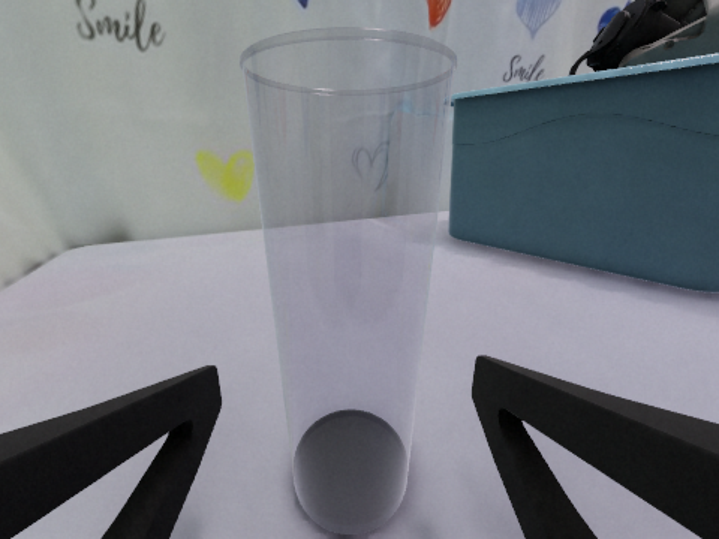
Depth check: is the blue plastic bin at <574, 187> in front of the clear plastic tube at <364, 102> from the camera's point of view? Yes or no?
no
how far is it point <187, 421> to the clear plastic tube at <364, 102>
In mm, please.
approximately 80 millimeters
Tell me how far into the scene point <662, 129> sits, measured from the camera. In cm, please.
approximately 24.5 centimeters
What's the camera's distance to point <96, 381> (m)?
approximately 0.153 meters
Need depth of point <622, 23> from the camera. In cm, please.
approximately 31.2 centimeters
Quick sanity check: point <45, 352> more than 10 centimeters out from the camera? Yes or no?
yes
